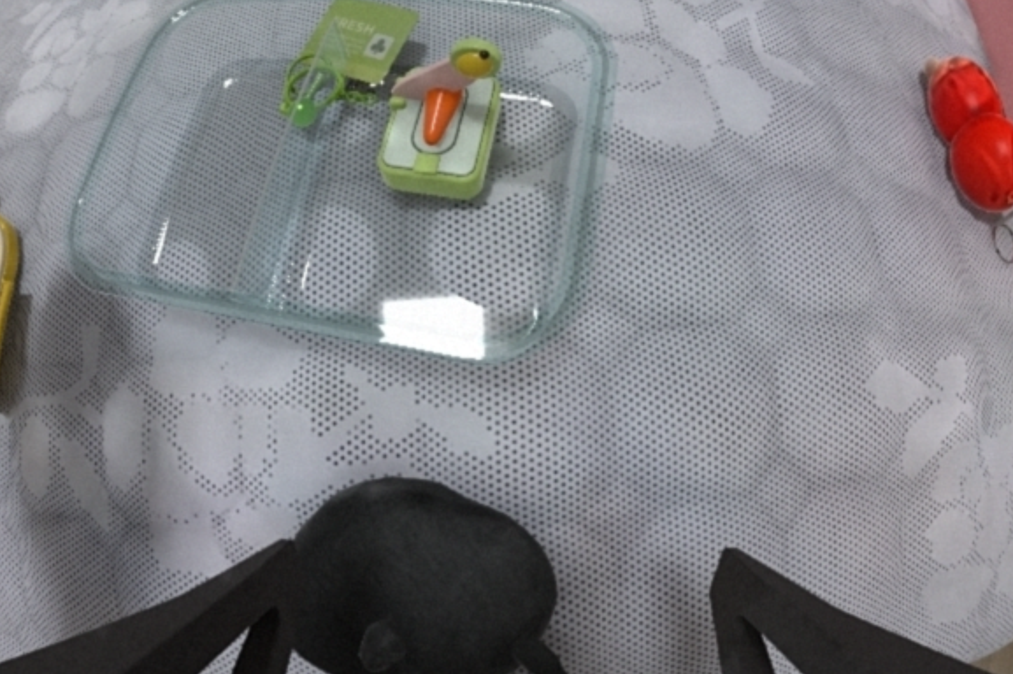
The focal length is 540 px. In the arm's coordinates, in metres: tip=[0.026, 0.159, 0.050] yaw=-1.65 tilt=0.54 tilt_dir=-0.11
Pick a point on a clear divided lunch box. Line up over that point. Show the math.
Clear divided lunch box: pixel (202, 136)
Spot straight below the gripper: (504, 532)
Gap right in the image ≈ -0.141 m
Gap up in the image ≈ 0.158 m
Image right, in the arm's axes = (cos(yaw), sin(yaw)) = (cos(-1.65), sin(-1.65)) = (-0.079, -0.997)
Image up, in the arm's axes = (-sin(yaw), cos(yaw)) = (0.997, -0.079)
Move = gap right × image right + gap up × image up = -0.141 × (-0.079, -0.997) + 0.158 × (0.997, -0.079) = (0.169, 0.128) m
New position = tip + move = (0.026, 0.159) + (0.169, 0.128) = (0.195, 0.287) m
Distance to move = √(0.169² + 0.128²) = 0.212 m
Lined up to begin with (within 0.02 m)? 0.212 ≥ 0.02, so no
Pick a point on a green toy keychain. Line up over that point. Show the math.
Green toy keychain: pixel (432, 141)
Spot straight below the gripper: (504, 532)
Gap right in the image ≈ -0.028 m
Gap up in the image ≈ 0.132 m
Image right, in the arm's axes = (cos(yaw), sin(yaw)) = (cos(-1.65), sin(-1.65)) = (-0.079, -0.997)
Image up, in the arm's axes = (-sin(yaw), cos(yaw)) = (0.997, -0.079)
Move = gap right × image right + gap up × image up = -0.028 × (-0.079, -0.997) + 0.132 × (0.997, -0.079) = (0.134, 0.017) m
New position = tip + move = (0.026, 0.159) + (0.134, 0.017) = (0.160, 0.176) m
Distance to move = √(0.134² + 0.017²) = 0.135 m
Lined up to begin with (within 0.02 m)? 0.135 ≥ 0.02, so no
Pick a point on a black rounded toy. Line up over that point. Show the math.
Black rounded toy: pixel (399, 550)
Spot straight below the gripper: (504, 532)
Gap right in the image ≈ -0.030 m
Gap up in the image ≈ -0.004 m
Image right, in the arm's axes = (cos(yaw), sin(yaw)) = (cos(-1.65), sin(-1.65)) = (-0.079, -0.997)
Image up, in the arm's axes = (-sin(yaw), cos(yaw)) = (0.997, -0.079)
Move = gap right × image right + gap up × image up = -0.030 × (-0.079, -0.997) + (-0.004) × (0.997, -0.079) = (-0.002, 0.030) m
New position = tip + move = (0.026, 0.159) + (-0.002, 0.030) = (0.024, 0.189) m
Distance to move = √((-0.002)² + 0.030²) = 0.030 m
Lined up to begin with (within 0.02 m)? 0.030 ≥ 0.02, so no
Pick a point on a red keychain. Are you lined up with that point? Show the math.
Red keychain: pixel (971, 114)
Spot straight below the gripper: (504, 532)
Gap right in the image ≈ 0.251 m
Gap up in the image ≈ 0.191 m
Image right, in the arm's axes = (cos(yaw), sin(yaw)) = (cos(-1.65), sin(-1.65)) = (-0.079, -0.997)
Image up, in the arm's axes = (-sin(yaw), cos(yaw)) = (0.997, -0.079)
Move = gap right × image right + gap up × image up = 0.251 × (-0.079, -0.997) + 0.191 × (0.997, -0.079) = (0.171, -0.265) m
New position = tip + move = (0.026, 0.159) + (0.171, -0.265) = (0.197, -0.106) m
Distance to move = √(0.171² + (-0.265)²) = 0.315 m
Lined up (within 0.02 m)? 0.315 ≥ 0.02, so no
